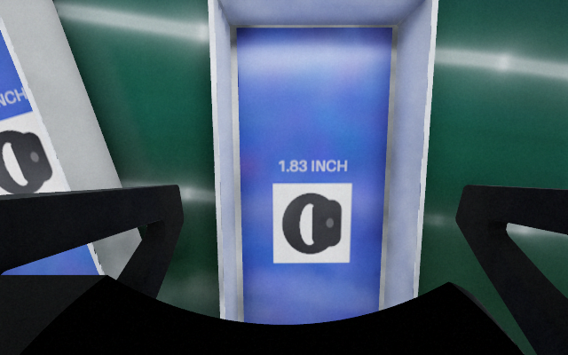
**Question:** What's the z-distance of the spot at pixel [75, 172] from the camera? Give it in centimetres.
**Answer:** Approximately 9.4 cm.

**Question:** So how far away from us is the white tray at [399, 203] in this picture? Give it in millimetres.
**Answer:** Approximately 106 mm.

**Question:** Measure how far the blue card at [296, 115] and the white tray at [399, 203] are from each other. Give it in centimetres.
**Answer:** Approximately 5.3 cm.

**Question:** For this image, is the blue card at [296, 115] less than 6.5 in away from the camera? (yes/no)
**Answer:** Yes.

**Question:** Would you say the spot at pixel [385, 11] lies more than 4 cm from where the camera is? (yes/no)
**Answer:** Yes.

